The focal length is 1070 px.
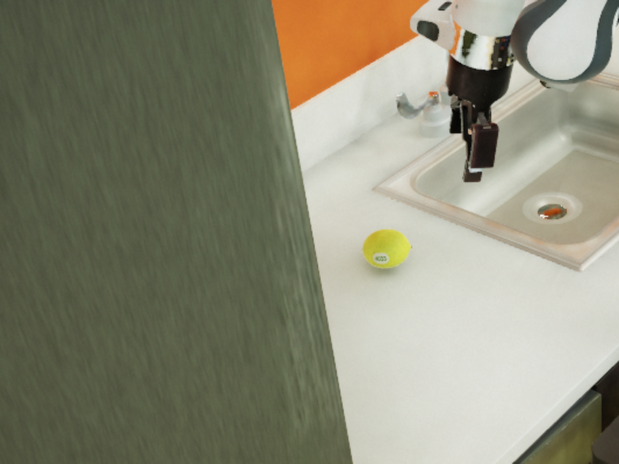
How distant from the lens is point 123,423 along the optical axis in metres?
0.70

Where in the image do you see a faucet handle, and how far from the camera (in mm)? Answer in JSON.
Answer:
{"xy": [404, 106], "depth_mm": 1615}

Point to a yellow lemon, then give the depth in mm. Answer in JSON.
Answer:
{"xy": [396, 249], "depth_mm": 1398}

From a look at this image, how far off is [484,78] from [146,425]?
66.9 centimetres

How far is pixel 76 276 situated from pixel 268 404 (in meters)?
0.22

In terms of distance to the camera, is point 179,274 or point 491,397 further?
point 491,397

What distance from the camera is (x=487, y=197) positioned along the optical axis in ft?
5.65

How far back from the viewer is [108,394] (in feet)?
2.25

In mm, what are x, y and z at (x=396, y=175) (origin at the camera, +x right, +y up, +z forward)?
(131, 85, 1618)

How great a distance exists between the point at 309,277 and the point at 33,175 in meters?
0.26

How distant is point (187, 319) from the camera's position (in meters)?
0.71

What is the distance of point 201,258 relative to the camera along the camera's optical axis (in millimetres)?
705

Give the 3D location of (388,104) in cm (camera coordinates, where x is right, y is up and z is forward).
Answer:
(13.0, 20.9, 176.6)

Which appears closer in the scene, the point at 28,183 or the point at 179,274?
the point at 28,183

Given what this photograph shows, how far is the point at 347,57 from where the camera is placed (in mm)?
1676

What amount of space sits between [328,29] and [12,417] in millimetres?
1093

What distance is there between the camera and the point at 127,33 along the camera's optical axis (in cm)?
60.7

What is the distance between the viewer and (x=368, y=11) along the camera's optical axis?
66.00 inches

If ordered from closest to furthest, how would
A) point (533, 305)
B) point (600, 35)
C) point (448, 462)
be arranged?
point (600, 35)
point (448, 462)
point (533, 305)
